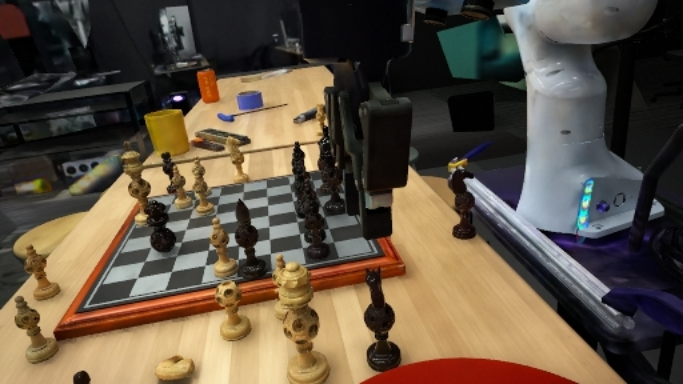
(1) How far is the blue tape roll at (x=251, y=99) from me, looking through this camera? A rough figure will do.
Solution: 158 centimetres
(2) I'd like to know how much farther the spot at (x=550, y=6) is than the spot at (x=276, y=271) from where the camera is. A rough figure will do.
Solution: 16 centimetres
(3) The spot at (x=220, y=338) closer than 20 centimetres to the lens?
Solution: nope
(4) Give me the depth of the spot at (x=642, y=266). A rough figure will do.
Solution: 65 centimetres
